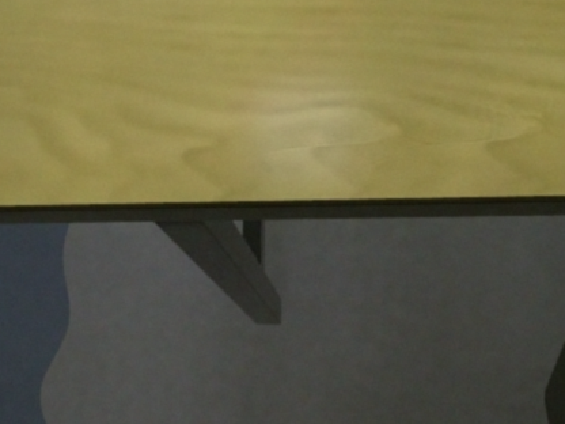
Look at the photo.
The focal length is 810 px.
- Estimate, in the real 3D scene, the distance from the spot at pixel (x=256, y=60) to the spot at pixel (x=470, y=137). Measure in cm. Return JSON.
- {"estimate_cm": 7.9}
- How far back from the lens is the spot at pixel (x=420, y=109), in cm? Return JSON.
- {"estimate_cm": 27.7}
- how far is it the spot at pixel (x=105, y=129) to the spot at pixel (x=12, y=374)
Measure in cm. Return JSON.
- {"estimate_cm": 39.9}
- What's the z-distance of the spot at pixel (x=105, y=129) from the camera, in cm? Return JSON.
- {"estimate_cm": 28.7}
